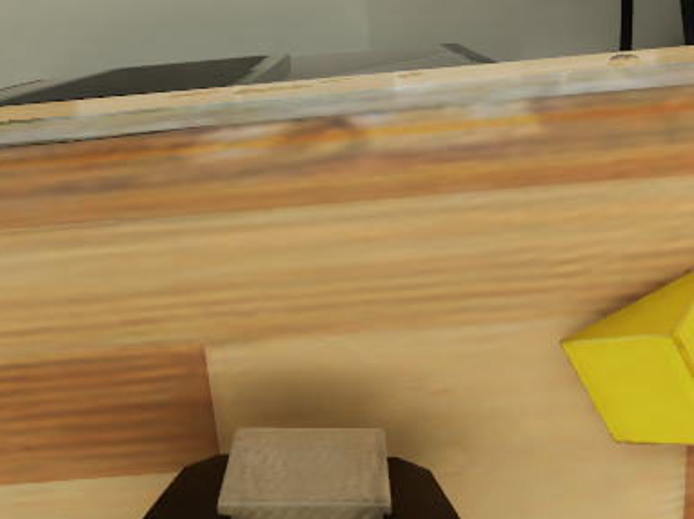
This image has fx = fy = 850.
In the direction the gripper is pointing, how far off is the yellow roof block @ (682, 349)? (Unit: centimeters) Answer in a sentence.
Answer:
The remaining forward travel before the fingers are even with the yellow roof block @ (682, 349) is 0.7 cm.
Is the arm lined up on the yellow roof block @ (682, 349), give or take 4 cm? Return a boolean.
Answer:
False
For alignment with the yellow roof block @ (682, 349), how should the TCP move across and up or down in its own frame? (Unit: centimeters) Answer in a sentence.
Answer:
The in-plane displacement from the gripper axis to the yellow roof block @ (682, 349) amounts to 7.3 cm to the right and 3.0 cm up.
